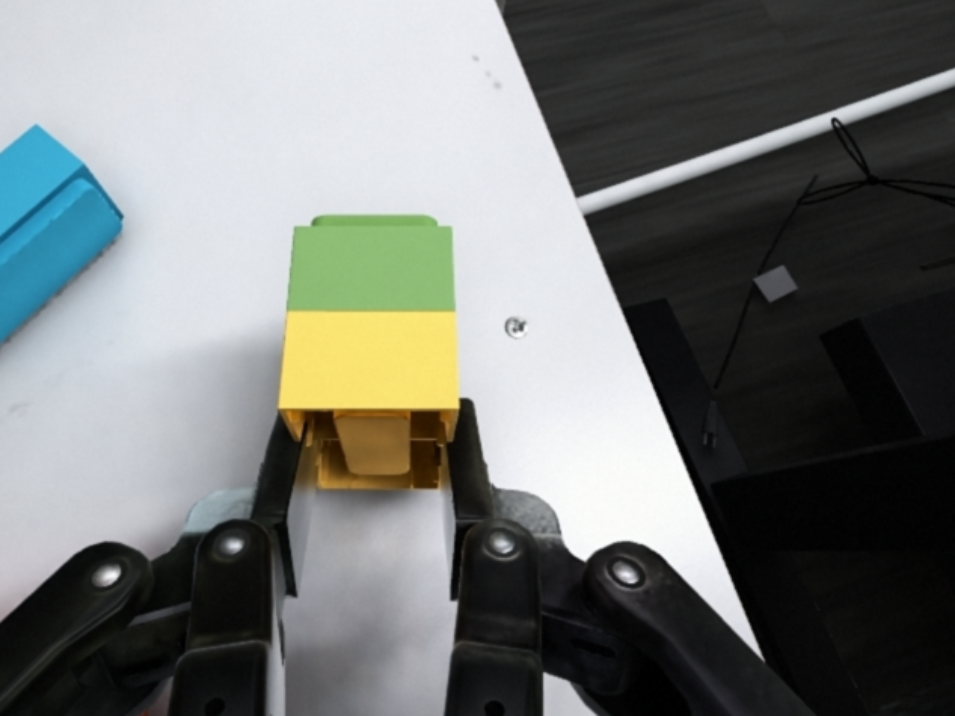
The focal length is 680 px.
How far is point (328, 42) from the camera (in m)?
0.238
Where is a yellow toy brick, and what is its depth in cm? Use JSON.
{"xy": [373, 442], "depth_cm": 14.2}
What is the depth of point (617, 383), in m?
0.201
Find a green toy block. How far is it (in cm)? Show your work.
Location: (406, 260)
Endpoints: (291, 263), (453, 263)
Apparent size = 453 − 291 = 162 px
Real size ≈ 3.2 cm
Distance = focal length × real size ÷ apparent size = 680 × 3.2 ÷ 162 = 13.4 cm
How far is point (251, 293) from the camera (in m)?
0.205
